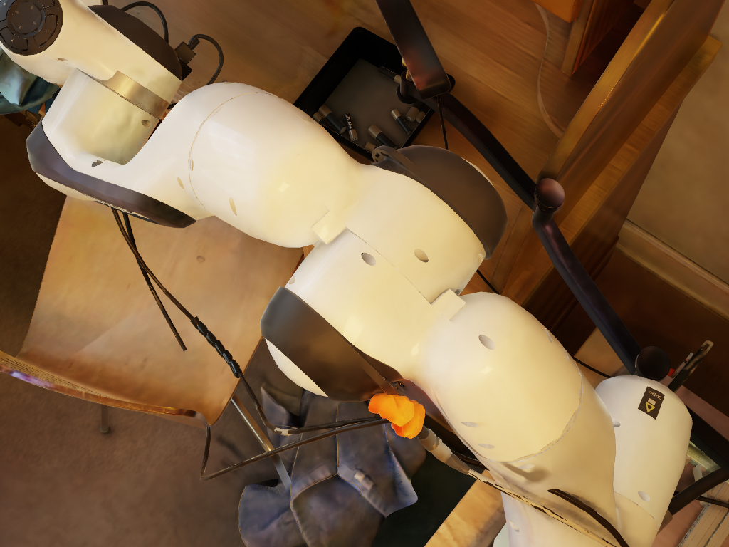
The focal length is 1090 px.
Distance (the surface at (119, 174), the surface at (208, 247)): 95cm.
Distance (the surface at (718, 39), the surface at (472, 201)): 104cm.
Distance (the surface at (20, 337), the surface at (25, 414)): 17cm.
range to the surface at (25, 414): 223cm.
range to the surface at (472, 201): 82cm.
which farther the surface at (208, 247) vs the surface at (119, 174): The surface at (208, 247).
nearer of the surface at (201, 346) and the surface at (20, 337): The surface at (201, 346).
the surface at (718, 39) depth estimate: 170cm.
